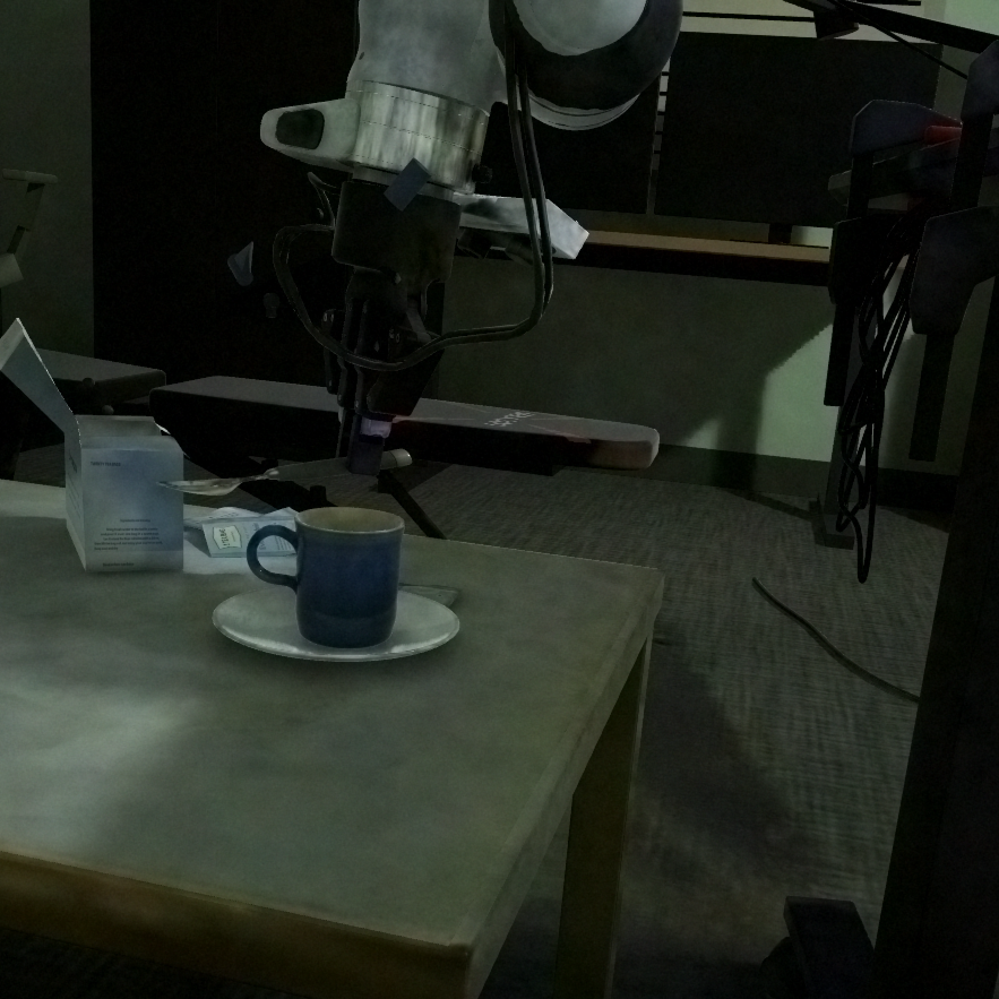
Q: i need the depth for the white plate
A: 718 mm
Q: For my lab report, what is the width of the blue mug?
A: 82 mm
